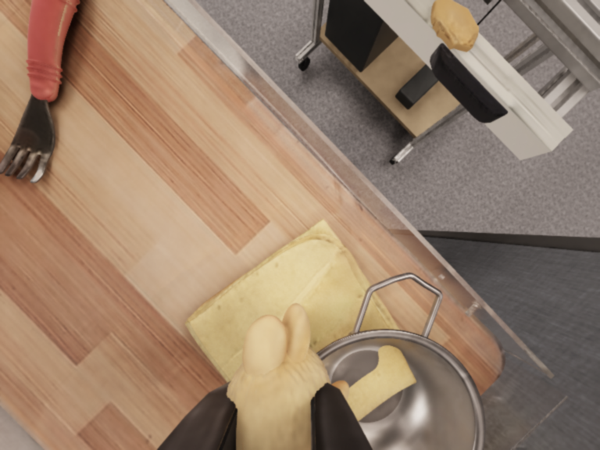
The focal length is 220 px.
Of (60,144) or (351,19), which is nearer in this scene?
(60,144)

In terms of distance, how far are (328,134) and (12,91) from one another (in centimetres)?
70.2

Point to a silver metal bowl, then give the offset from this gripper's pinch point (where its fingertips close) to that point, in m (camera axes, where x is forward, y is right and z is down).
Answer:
(419, 412), offset (0.052, 0.079, 0.047)

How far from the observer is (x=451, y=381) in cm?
11.4

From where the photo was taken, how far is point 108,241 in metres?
0.136

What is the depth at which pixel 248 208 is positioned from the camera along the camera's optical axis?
0.137 m

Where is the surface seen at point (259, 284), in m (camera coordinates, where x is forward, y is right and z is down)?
(0.130, -0.024, 0.036)

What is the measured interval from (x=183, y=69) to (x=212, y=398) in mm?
175

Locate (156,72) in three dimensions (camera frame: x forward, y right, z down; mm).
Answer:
(136, -91, -97)

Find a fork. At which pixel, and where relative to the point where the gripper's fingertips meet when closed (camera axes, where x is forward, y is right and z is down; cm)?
[48, 46], offset (4.7, -13.7, -16.7)

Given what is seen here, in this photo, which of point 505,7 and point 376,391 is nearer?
point 376,391

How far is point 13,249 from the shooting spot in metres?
0.135

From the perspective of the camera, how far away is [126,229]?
0.447 feet

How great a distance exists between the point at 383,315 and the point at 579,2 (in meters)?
0.241

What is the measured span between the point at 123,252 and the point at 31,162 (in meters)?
0.078

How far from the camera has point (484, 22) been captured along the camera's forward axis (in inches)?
29.32

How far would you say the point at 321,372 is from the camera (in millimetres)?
73

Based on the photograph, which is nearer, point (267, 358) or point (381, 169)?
point (267, 358)

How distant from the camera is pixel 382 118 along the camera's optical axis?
74.1 cm
